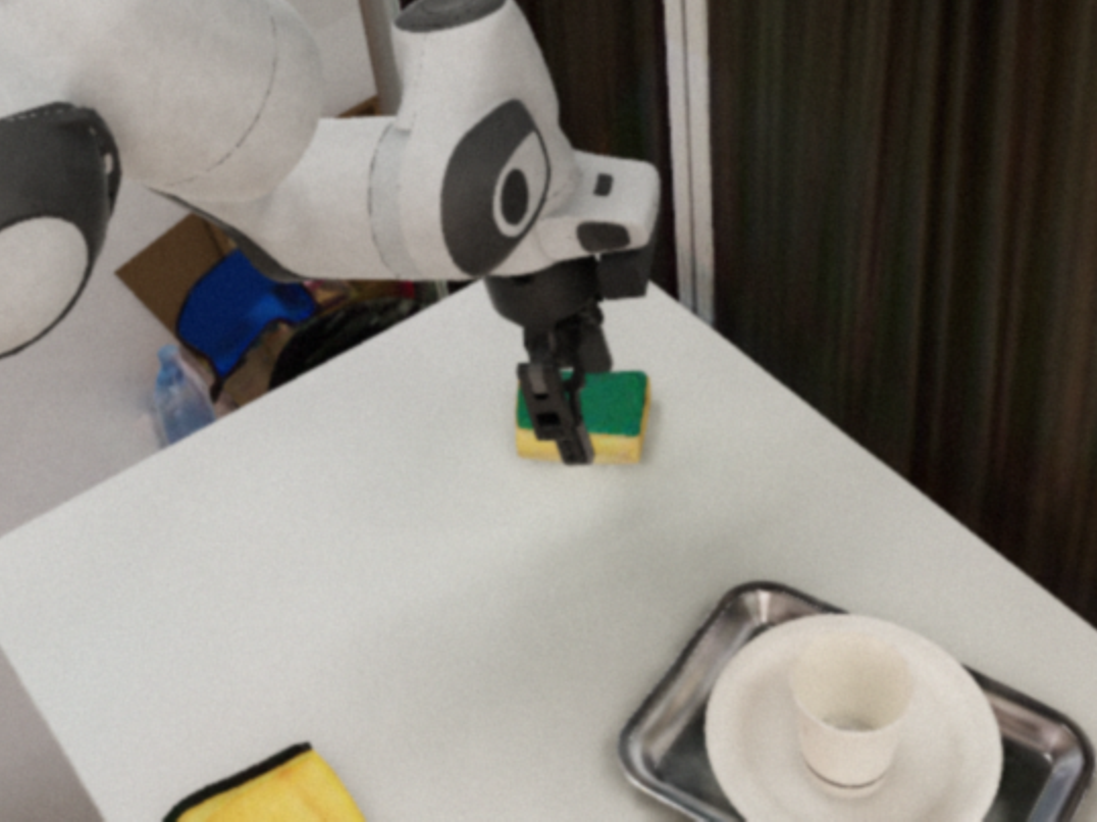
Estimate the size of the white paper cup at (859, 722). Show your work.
Physical span ≈ 10.5 cm
Opposite edges: (843, 628), (871, 792)
Span in pixels = sqrt((871 - 843)^2 + (792 - 628)^2) = 166 px
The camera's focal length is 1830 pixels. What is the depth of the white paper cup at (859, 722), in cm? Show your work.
Depth = focal length * physical span / span in pixels = 1830 * 10.5 / 166 = 115.8 cm
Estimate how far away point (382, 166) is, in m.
1.03
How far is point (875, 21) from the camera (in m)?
1.28
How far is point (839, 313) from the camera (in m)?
1.48
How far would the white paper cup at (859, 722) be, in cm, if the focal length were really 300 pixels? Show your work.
Depth = focal length * physical span / span in pixels = 300 * 10.5 / 166 = 19.0 cm
